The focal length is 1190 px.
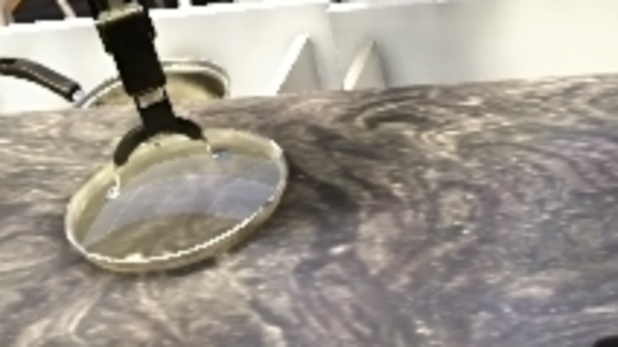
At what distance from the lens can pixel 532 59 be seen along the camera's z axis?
1.148 meters

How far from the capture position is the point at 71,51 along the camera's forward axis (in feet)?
4.336

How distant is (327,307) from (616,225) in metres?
0.180

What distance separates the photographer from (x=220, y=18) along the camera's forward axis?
4.084ft

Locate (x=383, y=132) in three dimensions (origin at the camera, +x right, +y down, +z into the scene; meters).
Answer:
(0.054, -0.030, 0.886)

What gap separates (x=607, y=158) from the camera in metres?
0.794

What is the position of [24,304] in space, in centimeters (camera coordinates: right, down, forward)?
(-19.5, 9.0, 80.4)

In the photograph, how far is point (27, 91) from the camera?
137.3cm

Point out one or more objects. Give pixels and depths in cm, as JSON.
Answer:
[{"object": "glass pot lid", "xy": [144, 182], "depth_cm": 84.5}]

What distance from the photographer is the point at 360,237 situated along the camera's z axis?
782mm

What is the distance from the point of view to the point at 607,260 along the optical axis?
27.86 inches

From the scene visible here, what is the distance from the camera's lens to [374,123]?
0.899m
